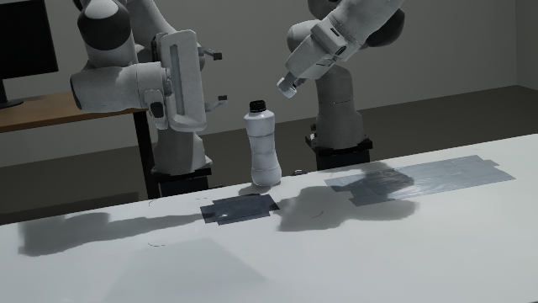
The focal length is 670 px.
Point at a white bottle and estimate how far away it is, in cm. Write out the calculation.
Location: (261, 167)
Opposite edges: (256, 100), (268, 185)
Size in pixels = √((268 - 256)² + (185 - 100)²) = 86 px
Real size ≈ 18.4 cm
Depth = focal length × real size / size in pixels = 670 × 18.4 / 86 = 143.3 cm
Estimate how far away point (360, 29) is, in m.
1.246
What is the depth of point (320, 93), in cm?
202.1
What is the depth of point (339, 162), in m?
2.034
